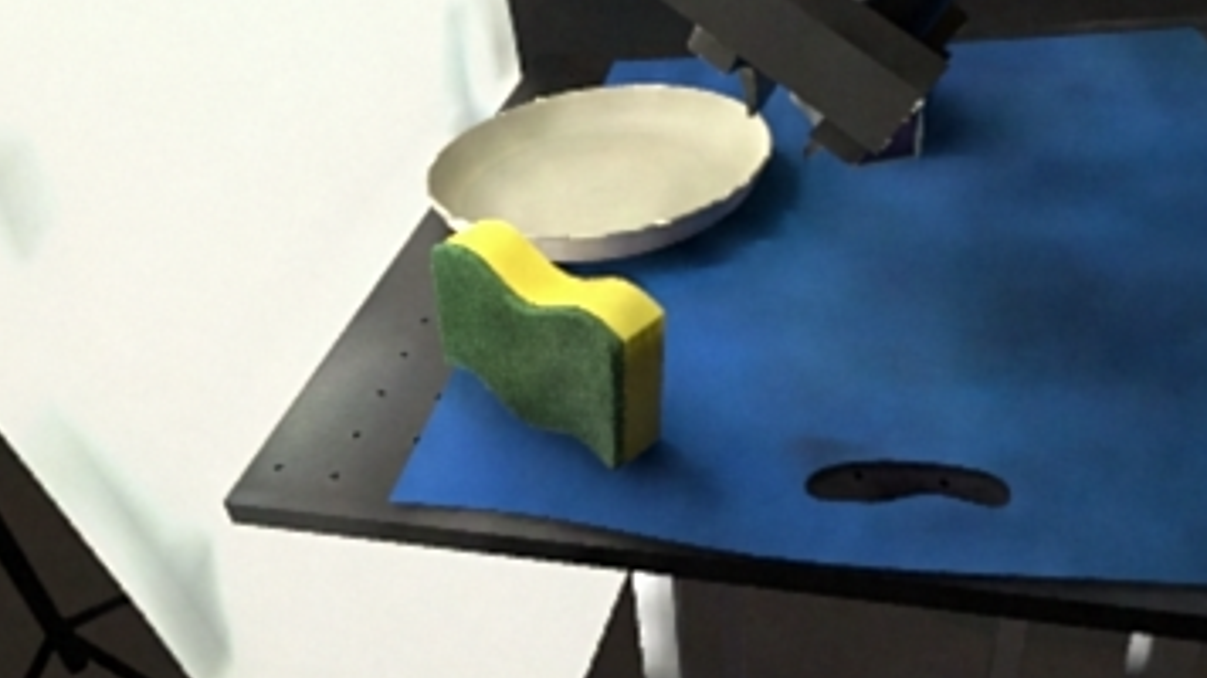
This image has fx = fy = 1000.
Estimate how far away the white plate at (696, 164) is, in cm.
57.6
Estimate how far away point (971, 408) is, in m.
0.390
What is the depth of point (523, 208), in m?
0.588
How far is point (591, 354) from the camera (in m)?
0.364
